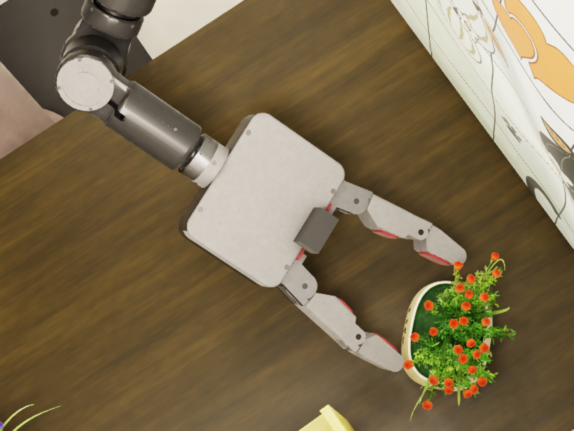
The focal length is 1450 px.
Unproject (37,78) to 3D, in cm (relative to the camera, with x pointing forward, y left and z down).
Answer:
(218.2, 37.4, -20.5)

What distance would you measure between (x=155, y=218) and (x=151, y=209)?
0.011 metres

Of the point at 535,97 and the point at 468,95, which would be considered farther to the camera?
the point at 468,95

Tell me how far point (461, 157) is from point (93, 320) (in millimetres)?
443

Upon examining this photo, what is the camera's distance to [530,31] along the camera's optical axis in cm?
111.0

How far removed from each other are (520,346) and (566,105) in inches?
18.81

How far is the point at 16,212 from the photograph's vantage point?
1.632 meters

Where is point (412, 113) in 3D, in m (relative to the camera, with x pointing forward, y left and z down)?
(1.618, -0.140, -0.114)

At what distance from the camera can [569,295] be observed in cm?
156.5

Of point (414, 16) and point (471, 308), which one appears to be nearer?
point (471, 308)

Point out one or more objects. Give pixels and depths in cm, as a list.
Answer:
- red flowered plant (444, 339): 150.3 cm

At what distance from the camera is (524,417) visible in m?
1.544

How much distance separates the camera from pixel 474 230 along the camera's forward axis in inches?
62.50

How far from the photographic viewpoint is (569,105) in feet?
3.730

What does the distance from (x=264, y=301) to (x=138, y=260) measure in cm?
14.8

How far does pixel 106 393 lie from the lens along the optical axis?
158.4cm

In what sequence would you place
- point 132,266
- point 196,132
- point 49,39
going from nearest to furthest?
1. point 196,132
2. point 132,266
3. point 49,39

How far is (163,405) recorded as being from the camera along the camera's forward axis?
1.577 metres
